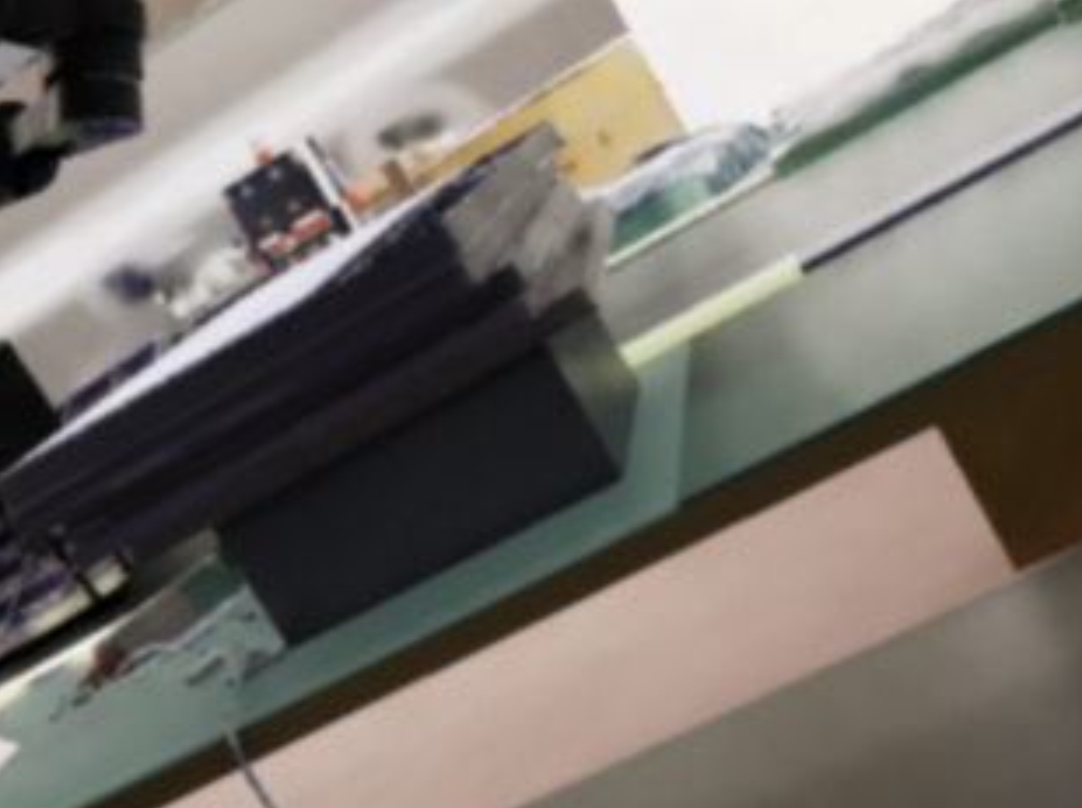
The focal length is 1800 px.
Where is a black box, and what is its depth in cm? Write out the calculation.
Position in the image: (362, 508)
Endpoints: (405, 420), (479, 552)
Size in pixels = √((479 - 405)² + (552 - 420)²) = 151 px
Physical size ≈ 10.0 cm
Distance = focal length · physical size / size in pixels = 1800 · 10.0 / 151 = 119.2 cm
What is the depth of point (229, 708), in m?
1.141
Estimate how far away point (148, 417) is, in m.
1.141
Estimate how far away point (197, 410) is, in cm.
113.7
